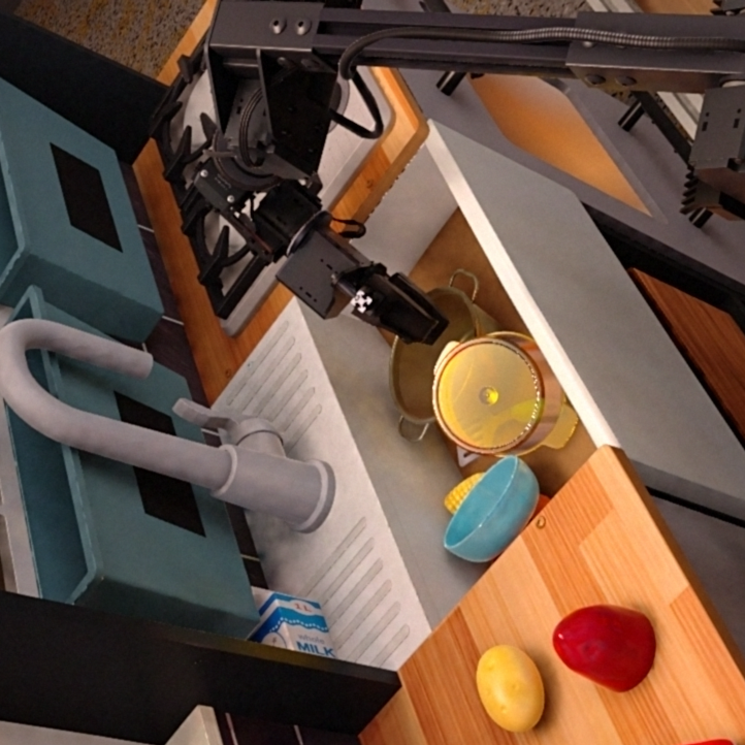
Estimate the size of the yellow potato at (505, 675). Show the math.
True size ≈ 4.6 cm
Edge pixels: (496, 645), (524, 730)
Size in the image = √((524 − 496)² + (730 − 645)²) = 89 px
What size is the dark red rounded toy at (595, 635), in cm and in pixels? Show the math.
True size ≈ 5.2 cm
Edge pixels: (561, 619), (652, 664)
Size in the image = √((652 − 561)² + (664 − 619)²) = 102 px
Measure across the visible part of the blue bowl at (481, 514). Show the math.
True size ≈ 6.9 cm
Edge pixels: (461, 557), (528, 467)
Size in the image = √((528 − 461)² + (557 − 467)²) = 112 px
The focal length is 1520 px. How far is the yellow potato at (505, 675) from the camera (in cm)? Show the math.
Distance from the camera = focal length × true size ÷ size in the image = 1520 × 4.6 ÷ 89 = 78.6 cm
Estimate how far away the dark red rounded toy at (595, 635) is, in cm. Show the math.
Distance from the camera = focal length × true size ÷ size in the image = 1520 × 5.2 ÷ 102 = 77.5 cm
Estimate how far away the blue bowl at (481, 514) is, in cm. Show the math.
Distance from the camera = focal length × true size ÷ size in the image = 1520 × 6.9 ÷ 112 = 93.6 cm
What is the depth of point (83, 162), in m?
1.223
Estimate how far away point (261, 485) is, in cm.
96.4
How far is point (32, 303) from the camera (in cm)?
100.1
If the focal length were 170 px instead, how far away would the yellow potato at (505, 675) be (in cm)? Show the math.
Distance from the camera = focal length × true size ÷ size in the image = 170 × 4.6 ÷ 89 = 8.8 cm
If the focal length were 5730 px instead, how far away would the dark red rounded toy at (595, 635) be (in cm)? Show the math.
Distance from the camera = focal length × true size ÷ size in the image = 5730 × 5.2 ÷ 102 = 292.1 cm
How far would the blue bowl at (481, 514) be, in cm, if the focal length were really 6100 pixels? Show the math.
Distance from the camera = focal length × true size ÷ size in the image = 6100 × 6.9 ÷ 112 = 375.8 cm
